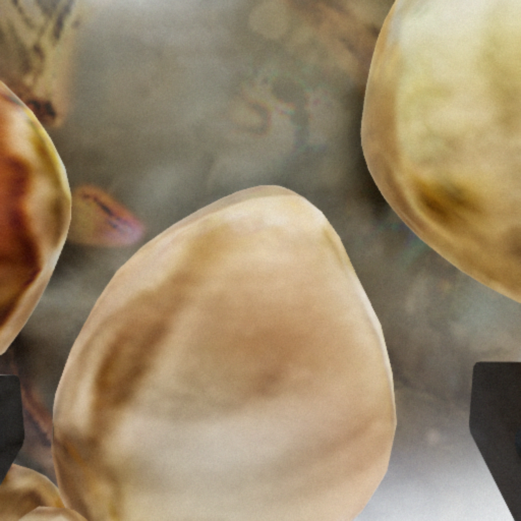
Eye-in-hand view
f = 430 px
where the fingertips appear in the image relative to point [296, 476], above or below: above
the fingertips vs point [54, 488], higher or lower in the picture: higher
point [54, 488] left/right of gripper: left
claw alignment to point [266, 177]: 0 centimeters to the right / 5 centimeters up
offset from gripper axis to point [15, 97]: 5 centimeters to the left / 6 centimeters up
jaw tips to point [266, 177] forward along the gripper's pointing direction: 6 centimeters
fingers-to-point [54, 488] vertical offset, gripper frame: 3 centimeters down
